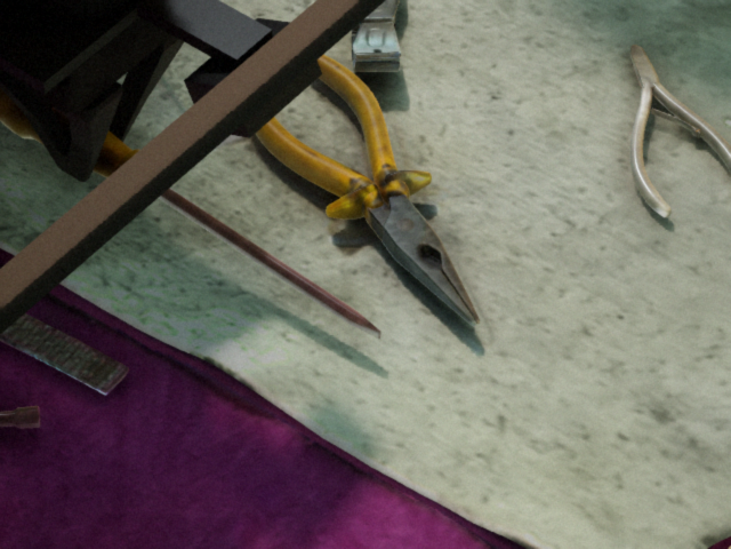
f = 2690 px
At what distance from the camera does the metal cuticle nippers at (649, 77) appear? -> about 1143 millimetres
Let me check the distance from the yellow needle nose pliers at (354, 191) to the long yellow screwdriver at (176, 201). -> about 72 millimetres
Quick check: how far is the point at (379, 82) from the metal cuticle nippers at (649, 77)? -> about 114 millimetres
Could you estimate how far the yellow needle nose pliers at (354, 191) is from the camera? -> about 1082 millimetres
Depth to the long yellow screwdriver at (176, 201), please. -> about 1071 millimetres
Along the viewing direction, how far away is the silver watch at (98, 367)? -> about 1039 millimetres
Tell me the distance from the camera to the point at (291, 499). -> about 1004 millimetres
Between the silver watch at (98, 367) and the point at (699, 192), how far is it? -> about 259 millimetres
